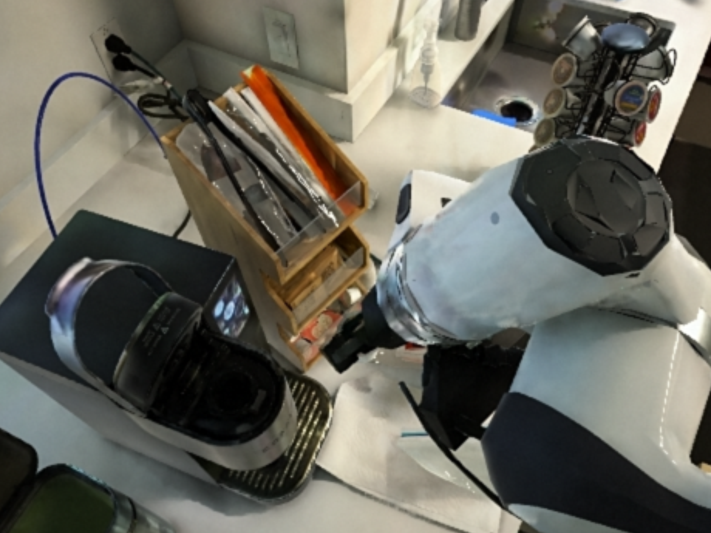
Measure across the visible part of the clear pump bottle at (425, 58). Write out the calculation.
Real span ≈ 17.4 cm
Opposite edges: (425, 25), (425, 108)
Apparent span = 108 − 25 = 83 px
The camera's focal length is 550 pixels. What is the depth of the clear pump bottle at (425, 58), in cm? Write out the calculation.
Depth = focal length × real span ÷ apparent span = 550 × 17.4 ÷ 83 = 115.3 cm
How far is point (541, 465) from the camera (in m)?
0.263
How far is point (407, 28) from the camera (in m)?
1.228
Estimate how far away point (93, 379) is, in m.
0.506
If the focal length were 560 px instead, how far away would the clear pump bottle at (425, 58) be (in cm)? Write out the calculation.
Depth = focal length × real span ÷ apparent span = 560 × 17.4 ÷ 83 = 117.4 cm
